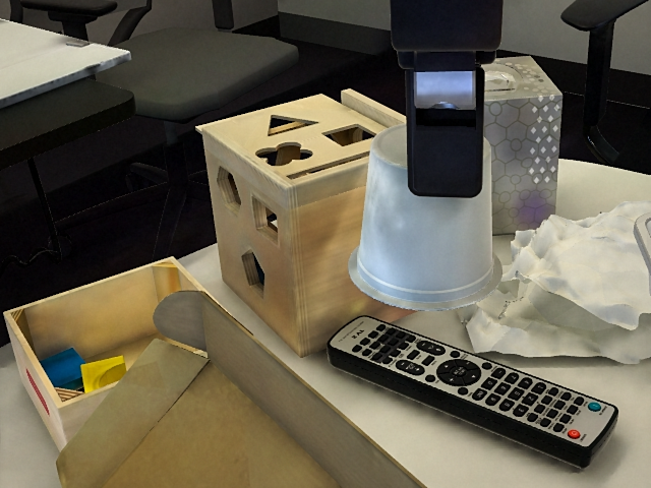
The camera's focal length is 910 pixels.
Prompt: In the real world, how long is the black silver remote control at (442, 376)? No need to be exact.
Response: ~21 cm

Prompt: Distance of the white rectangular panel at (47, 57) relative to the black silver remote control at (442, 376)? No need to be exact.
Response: ~50 cm

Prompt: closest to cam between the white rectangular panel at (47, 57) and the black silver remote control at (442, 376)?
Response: the black silver remote control

